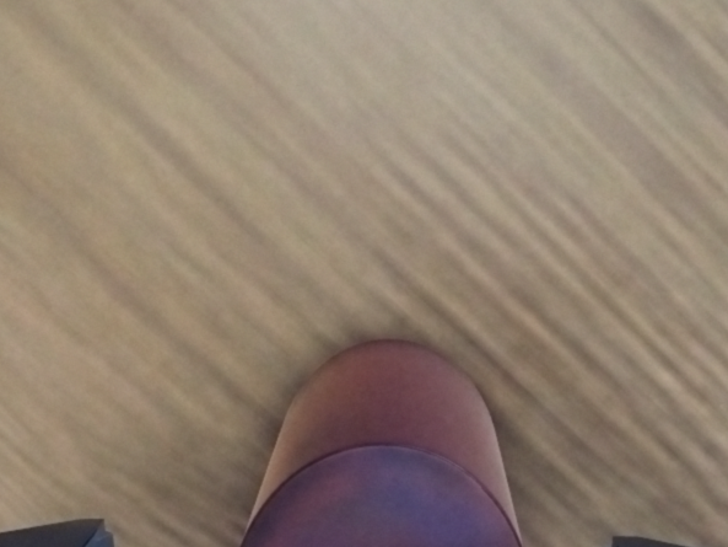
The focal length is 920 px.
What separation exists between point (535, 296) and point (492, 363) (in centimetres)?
1.2

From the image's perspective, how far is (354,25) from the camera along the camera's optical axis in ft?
0.409

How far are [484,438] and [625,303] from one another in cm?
3.3

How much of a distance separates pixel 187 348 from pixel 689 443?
7.6cm

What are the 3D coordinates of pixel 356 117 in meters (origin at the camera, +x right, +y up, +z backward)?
(-0.001, 0.021, -0.127)

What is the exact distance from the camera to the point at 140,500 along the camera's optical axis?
141 mm

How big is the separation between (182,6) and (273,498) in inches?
2.64

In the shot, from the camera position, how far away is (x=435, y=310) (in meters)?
0.133

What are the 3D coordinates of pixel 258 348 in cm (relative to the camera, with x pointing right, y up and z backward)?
(-1.5, -1.1, -13.5)

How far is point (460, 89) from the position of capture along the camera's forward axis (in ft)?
0.413

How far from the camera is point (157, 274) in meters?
0.133

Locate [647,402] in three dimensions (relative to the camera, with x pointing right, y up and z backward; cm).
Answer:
(4.2, -1.9, -13.4)

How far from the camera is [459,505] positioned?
97mm

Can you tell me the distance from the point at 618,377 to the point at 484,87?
0.152 ft

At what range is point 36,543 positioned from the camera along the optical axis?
0.090 metres

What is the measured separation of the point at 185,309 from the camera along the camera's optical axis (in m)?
0.134

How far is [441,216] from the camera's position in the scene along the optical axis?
0.130 metres

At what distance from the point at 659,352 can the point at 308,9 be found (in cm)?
6.9
